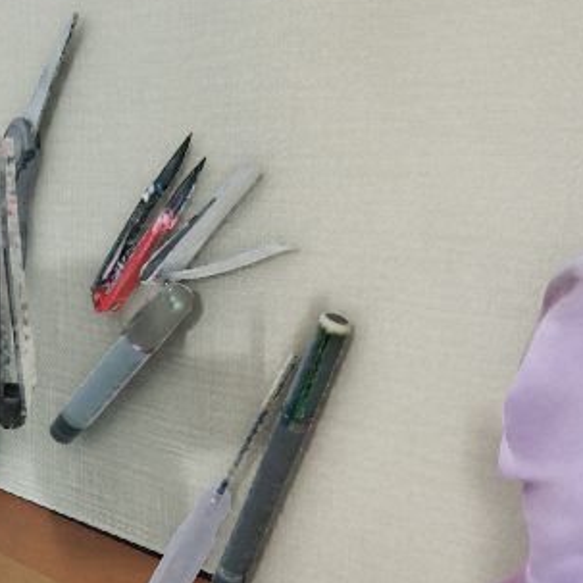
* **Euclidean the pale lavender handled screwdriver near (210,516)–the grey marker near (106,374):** 0.09 m
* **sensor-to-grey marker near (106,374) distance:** 0.41 m
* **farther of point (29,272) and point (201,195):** point (29,272)
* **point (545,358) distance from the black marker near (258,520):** 0.18 m
